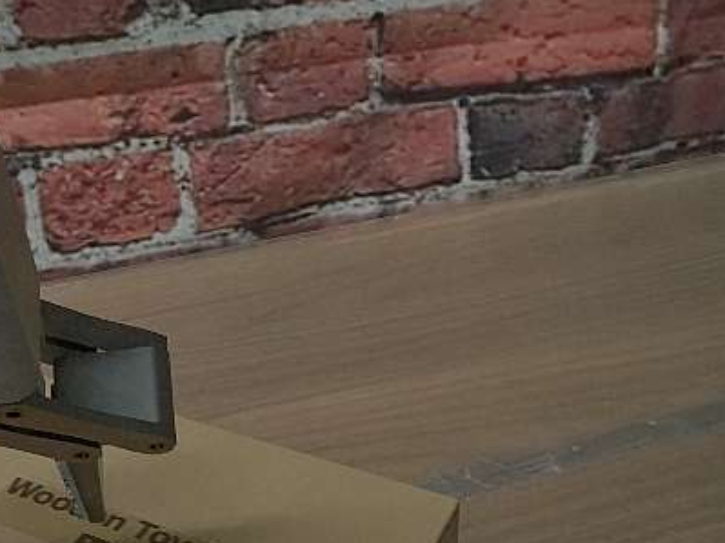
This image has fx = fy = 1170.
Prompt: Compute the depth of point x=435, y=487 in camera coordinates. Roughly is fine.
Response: about 0.55 m

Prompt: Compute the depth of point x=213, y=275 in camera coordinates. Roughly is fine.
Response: about 0.73 m

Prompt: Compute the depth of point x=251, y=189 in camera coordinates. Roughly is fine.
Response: about 0.75 m

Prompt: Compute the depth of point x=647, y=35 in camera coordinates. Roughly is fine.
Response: about 0.80 m

